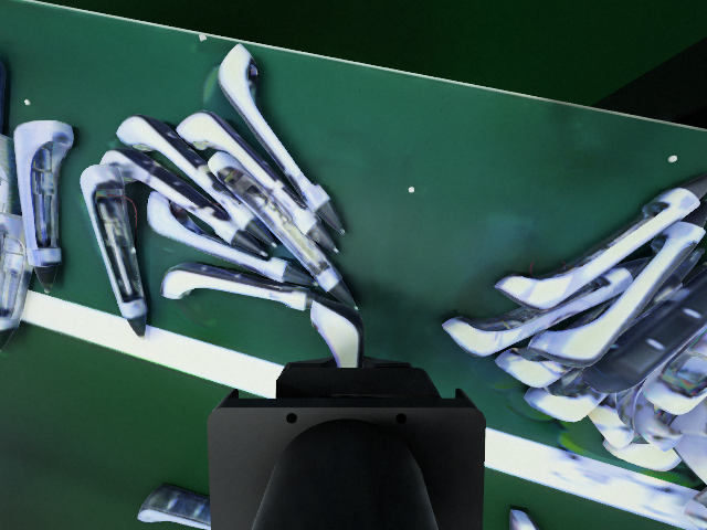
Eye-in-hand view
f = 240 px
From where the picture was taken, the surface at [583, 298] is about 19.9cm away.
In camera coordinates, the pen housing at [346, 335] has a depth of 16.1cm.
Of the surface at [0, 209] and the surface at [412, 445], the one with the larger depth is the surface at [0, 209].
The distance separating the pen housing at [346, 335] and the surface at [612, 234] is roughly 24.3cm.
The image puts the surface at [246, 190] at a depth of 22.6cm.
